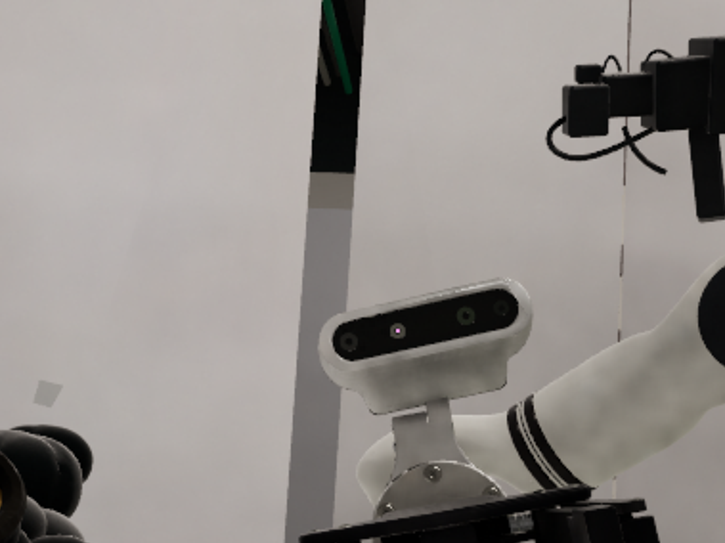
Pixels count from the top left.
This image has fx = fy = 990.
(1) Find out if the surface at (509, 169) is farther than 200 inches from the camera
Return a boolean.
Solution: False
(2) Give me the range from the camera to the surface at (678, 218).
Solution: 60.2 inches.
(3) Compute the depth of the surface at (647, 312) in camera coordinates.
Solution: 59.1 inches.
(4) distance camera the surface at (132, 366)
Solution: 33.0 inches.
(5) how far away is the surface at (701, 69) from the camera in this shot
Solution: 27.1 inches.
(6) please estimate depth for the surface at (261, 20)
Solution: 35.7 inches.
